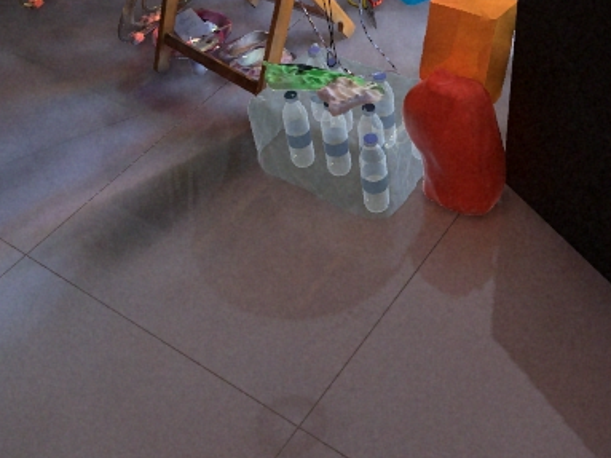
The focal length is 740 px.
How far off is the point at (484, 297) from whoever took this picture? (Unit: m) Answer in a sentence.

In camera coordinates, the point at (484, 297) has a depth of 1.41 m.

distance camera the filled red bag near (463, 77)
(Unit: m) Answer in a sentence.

Looking through the camera, the filled red bag near (463, 77) is about 1.36 m away.

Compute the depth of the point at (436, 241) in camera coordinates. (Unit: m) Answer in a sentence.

The estimated depth of the point at (436, 241) from the camera is 1.52 m.

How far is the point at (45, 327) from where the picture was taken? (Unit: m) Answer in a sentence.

The point at (45, 327) lies at roughly 1.52 m from the camera.

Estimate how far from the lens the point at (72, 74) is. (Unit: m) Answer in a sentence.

The z-distance from the camera to the point at (72, 74) is 2.08 m.

